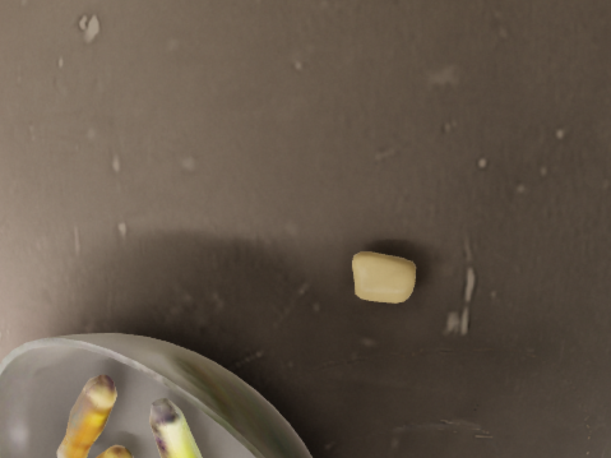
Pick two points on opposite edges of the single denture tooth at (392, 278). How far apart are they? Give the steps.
Physical size ≈ 1.1 cm
Edge pixels: (353, 274), (415, 281)
Size in pixels = √((415 − 353)² + (281 − 274)²) = 62 px
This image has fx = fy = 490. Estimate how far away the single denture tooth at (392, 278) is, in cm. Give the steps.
Distance = focal length × physical size / size in pixels = 490 × 1.1 / 62 = 8.7 cm
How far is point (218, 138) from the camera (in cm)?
9.3
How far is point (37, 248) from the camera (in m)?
0.112
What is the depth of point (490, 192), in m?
0.082
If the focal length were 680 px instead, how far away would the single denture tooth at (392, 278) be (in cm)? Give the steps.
Distance = focal length × physical size / size in pixels = 680 × 1.1 / 62 = 12.1 cm
